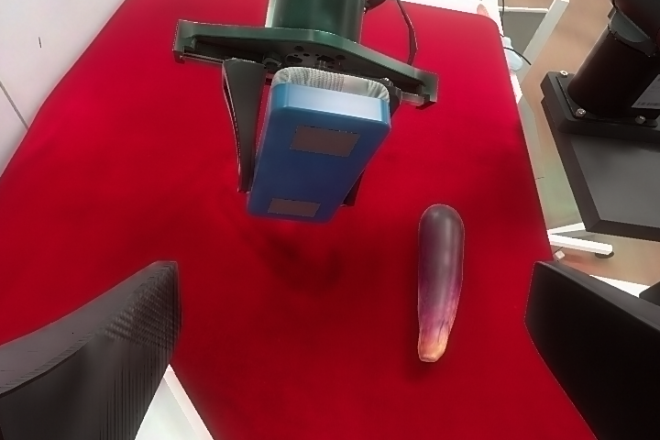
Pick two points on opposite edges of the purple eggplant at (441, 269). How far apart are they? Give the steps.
Real span ≈ 14.2 cm
Edges: (441, 204), (441, 355)
Span in pixels = 355 − 204 = 151 px
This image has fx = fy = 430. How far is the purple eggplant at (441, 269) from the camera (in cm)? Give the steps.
Depth = focal length × real span / span in pixels = 430 × 14.2 / 151 = 40.4 cm
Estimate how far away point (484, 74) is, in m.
0.641
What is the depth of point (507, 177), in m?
0.517
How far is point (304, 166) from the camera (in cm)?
21.7
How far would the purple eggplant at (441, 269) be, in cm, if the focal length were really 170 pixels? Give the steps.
Depth = focal length × real span / span in pixels = 170 × 14.2 / 151 = 16.0 cm
